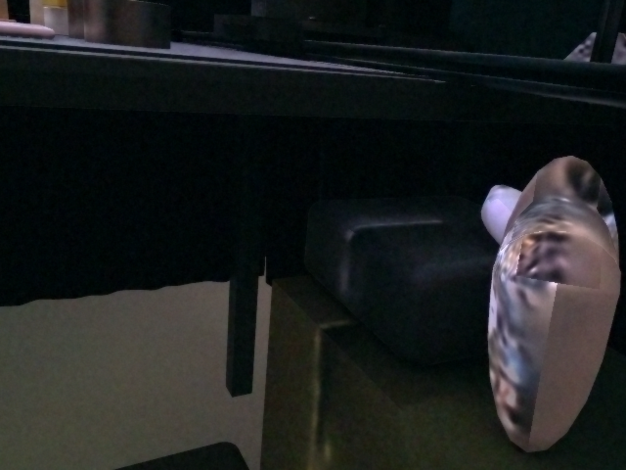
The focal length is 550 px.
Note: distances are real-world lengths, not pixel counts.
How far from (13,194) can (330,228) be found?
2.610ft

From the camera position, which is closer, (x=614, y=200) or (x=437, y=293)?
(x=437, y=293)

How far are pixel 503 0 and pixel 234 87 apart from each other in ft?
1.502

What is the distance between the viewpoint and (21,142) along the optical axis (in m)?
0.974

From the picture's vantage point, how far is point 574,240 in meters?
0.234

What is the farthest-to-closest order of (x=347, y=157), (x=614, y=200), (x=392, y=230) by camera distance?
(x=347, y=157) > (x=614, y=200) > (x=392, y=230)

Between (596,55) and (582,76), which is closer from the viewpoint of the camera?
(582,76)

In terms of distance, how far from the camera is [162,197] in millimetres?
1112

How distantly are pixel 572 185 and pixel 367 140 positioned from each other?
2.045 ft

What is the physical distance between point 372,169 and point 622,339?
497mm

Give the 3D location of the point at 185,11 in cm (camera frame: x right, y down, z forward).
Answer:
(-23.3, -40.8, 101.0)

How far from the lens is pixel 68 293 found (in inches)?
43.16

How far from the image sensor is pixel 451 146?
0.546 metres

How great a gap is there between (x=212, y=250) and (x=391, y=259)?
90.9 centimetres

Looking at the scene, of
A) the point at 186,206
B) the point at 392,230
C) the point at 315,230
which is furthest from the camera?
the point at 186,206

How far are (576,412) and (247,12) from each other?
980 mm

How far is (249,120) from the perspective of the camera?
1.067 metres

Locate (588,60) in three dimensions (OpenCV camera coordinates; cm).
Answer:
(23.3, -14.8, 46.0)

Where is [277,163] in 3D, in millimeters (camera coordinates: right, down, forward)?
(-75, -151, 1160)

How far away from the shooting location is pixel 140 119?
1057mm

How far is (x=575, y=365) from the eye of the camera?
0.248 m

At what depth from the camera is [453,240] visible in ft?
1.245

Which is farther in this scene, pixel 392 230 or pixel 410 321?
pixel 392 230
